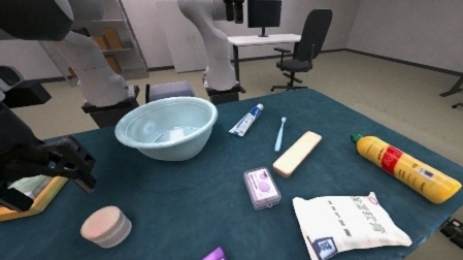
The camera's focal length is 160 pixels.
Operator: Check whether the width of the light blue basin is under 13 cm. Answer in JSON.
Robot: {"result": false}
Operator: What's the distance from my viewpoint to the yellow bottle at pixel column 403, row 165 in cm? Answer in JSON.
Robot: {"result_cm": 38.0}
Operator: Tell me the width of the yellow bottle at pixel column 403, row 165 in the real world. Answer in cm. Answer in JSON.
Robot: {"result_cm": 6.3}
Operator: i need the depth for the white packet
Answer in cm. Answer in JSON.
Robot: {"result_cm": 30.1}
